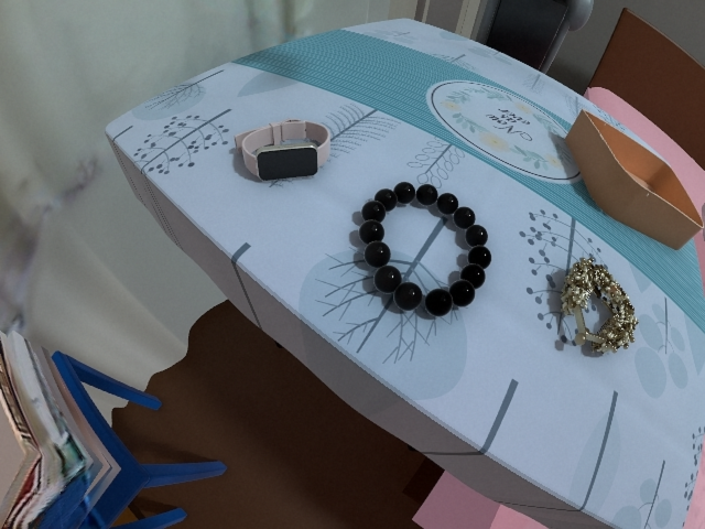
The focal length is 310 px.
**Question:** how far is the blue stool seen at x=127, y=477 from the pink smartwatch seen at x=296, y=155 in real life
(in centimeters) Roughly is fine.
**Answer:** 48 cm

**Question:** how far is the gold beaded accessory seen at x=589, y=280 from the black bead bracelet seen at x=479, y=257 in real life
(in centimeters) Roughly is fine.
**Answer:** 9 cm

**Question:** how far is the spot at pixel x=479, y=237 from the peach open box seen at x=654, y=205 in real life
(in centimeters) Roughly is fine.
**Answer:** 22 cm

**Question:** how far is the spot at pixel x=624, y=79 from the spot at pixel x=112, y=513 in real life
(in centimeters) Roughly is fine.
**Answer:** 235 cm

